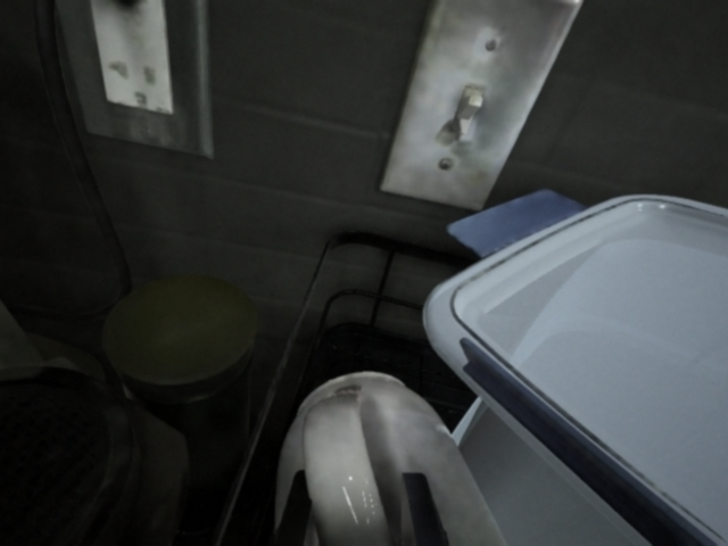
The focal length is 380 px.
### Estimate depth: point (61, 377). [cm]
12.5

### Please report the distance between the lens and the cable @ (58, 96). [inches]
5.5

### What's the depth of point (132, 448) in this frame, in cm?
11.5

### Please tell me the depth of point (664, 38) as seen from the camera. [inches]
7.1

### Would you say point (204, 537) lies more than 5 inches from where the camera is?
Yes

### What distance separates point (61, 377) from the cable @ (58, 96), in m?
0.101

